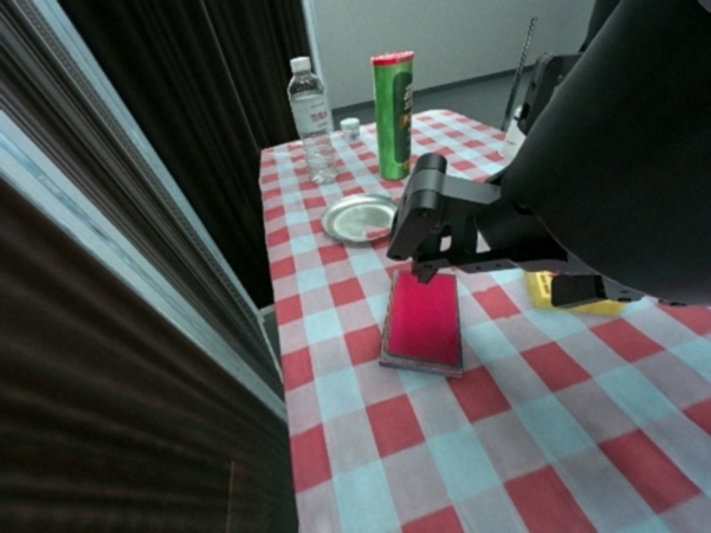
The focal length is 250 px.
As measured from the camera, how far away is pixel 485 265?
0.115 metres

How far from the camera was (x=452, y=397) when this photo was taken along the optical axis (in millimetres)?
232

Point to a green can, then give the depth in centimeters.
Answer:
[396, 147], 48.0 centimeters

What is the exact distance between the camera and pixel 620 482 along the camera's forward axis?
179 millimetres

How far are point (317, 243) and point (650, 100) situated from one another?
38.0 cm

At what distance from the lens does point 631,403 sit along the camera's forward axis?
21.1cm

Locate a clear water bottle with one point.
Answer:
(321, 157)

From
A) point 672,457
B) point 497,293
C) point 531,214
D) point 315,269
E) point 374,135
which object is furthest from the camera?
point 374,135

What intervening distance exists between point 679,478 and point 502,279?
197 mm

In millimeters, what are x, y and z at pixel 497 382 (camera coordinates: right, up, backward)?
(130, -106, -233)

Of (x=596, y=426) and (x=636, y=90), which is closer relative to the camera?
(x=636, y=90)

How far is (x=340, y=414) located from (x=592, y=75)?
0.256m

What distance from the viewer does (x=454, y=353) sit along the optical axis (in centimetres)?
24.6

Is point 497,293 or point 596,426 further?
point 497,293

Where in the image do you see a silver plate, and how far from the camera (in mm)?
[343,210], 468 mm

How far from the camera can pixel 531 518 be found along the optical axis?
172mm

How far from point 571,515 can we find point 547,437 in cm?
4.4

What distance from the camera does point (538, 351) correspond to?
251 mm

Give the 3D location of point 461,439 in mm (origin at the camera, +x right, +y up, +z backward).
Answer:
(87, -141, -208)

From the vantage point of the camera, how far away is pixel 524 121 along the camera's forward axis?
0.241m
